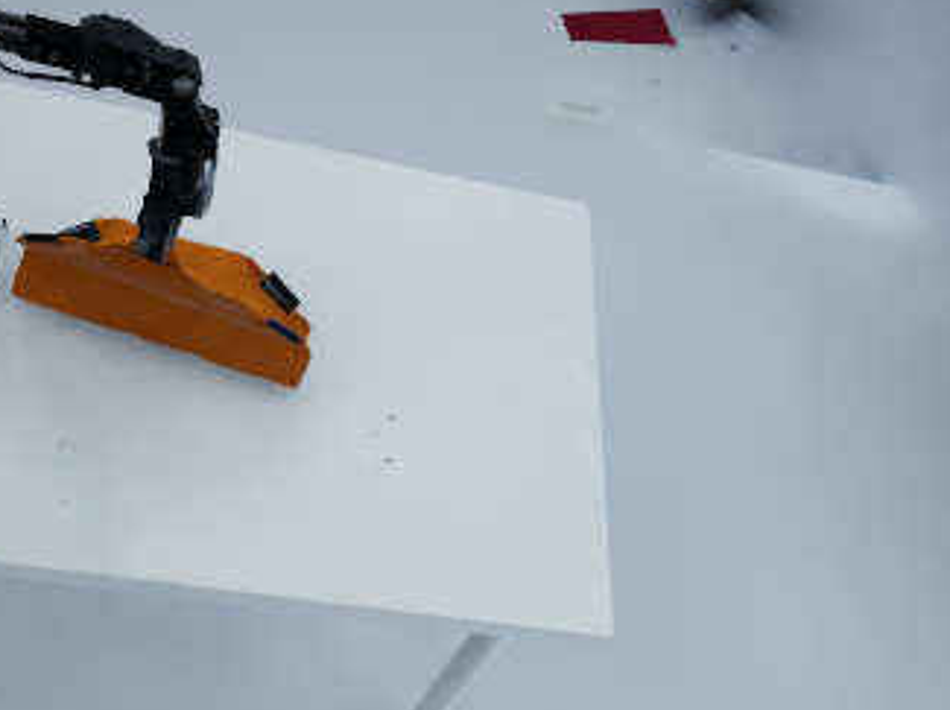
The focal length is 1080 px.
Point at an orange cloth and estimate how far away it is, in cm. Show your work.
Location: (100, 287)
Edge pixels: (18, 239), (309, 335)
Size in pixels = √((309 − 18)² + (335 − 239)²) = 306 px
True size ≈ 29.7 cm
Depth = focal length × true size / size in pixels = 1080 × 29.7 / 306 = 104.8 cm
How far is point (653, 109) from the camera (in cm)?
262.9
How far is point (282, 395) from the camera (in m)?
1.091
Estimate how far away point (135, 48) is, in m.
0.804
